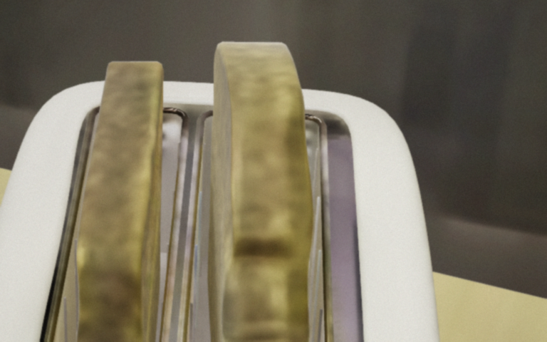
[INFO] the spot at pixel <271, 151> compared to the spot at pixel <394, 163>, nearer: The spot at pixel <271, 151>
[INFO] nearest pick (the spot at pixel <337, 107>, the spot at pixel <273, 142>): The spot at pixel <273, 142>
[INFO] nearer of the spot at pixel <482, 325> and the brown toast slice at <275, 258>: The brown toast slice at <275, 258>
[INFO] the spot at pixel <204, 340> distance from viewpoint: 21 inches
